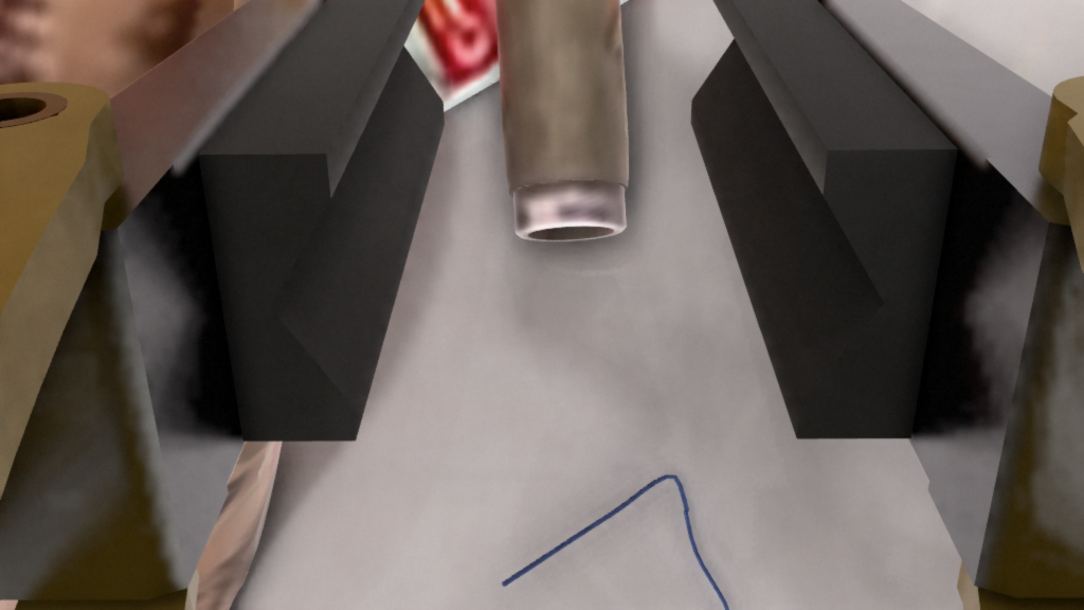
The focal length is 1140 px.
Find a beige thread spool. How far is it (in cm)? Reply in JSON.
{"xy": [574, 172], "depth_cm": 15.2}
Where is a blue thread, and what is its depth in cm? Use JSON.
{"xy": [621, 507], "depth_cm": 14.9}
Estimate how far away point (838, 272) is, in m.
0.08
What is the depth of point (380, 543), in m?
0.17
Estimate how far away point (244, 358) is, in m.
0.07
